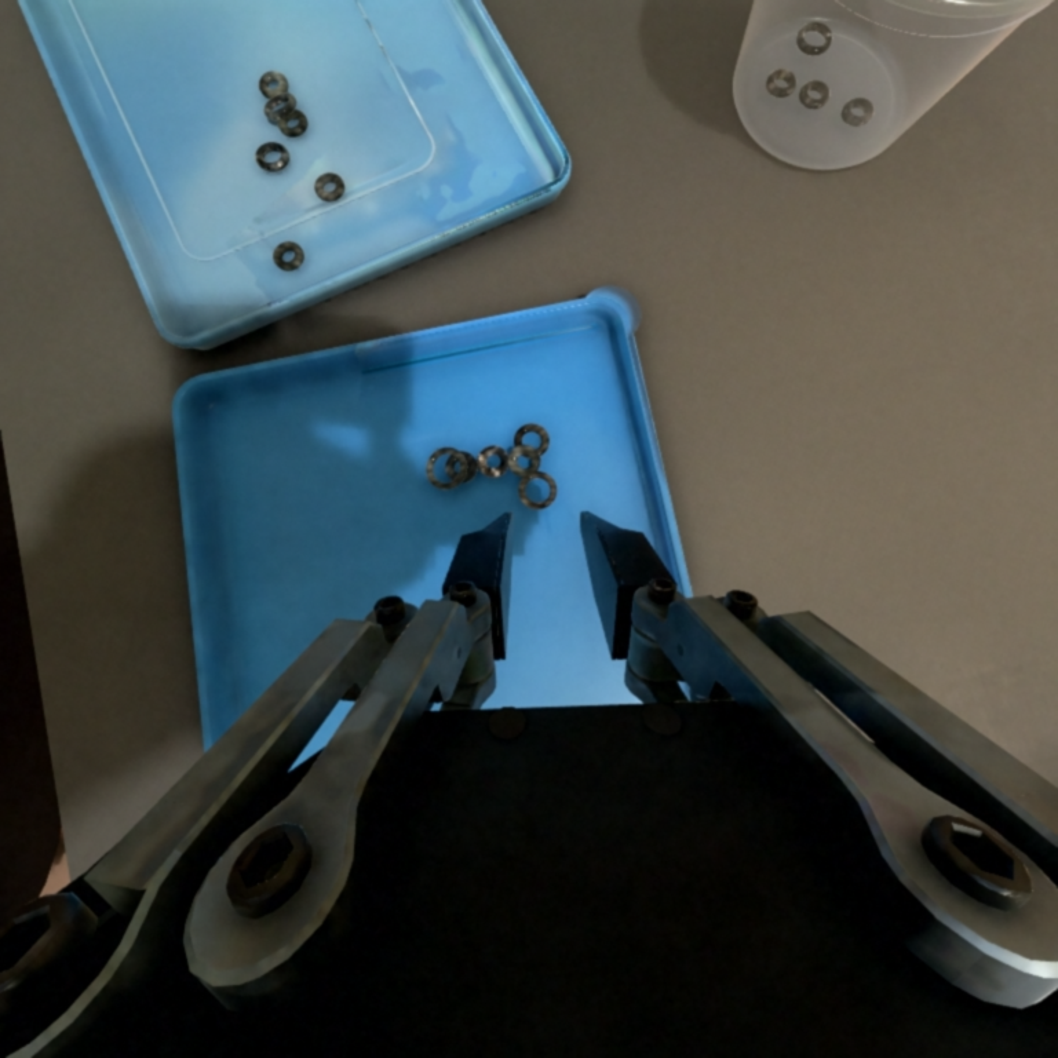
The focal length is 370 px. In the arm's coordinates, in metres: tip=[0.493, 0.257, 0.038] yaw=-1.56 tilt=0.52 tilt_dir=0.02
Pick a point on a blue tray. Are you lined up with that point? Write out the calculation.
Blue tray: pixel (418, 91)
Where the gripper would land: (544, 526)
Error right in the image: about -0.060 m
Error up in the image: about 0.224 m
Image right, in the arm's axes = (cos(yaw), sin(yaw)) = (cos(-1.56), sin(-1.56)) = (0.011, -1.000)
Image up, in the arm's axes = (-sin(yaw), cos(yaw)) = (1.000, 0.011)
Move = error right * image right + error up * image up = -0.060 * (0.011, -1.000) + 0.224 * (1.000, 0.011) = (0.223, 0.062) m
Goal = tip + move = (0.493, 0.257) + (0.223, 0.062) = (0.716, 0.319) m
Distance to move = sqrt(0.223^2 + 0.062^2) = 0.231 m
Lined up (within 0.02 m)? 0.231 >= 0.02, so no
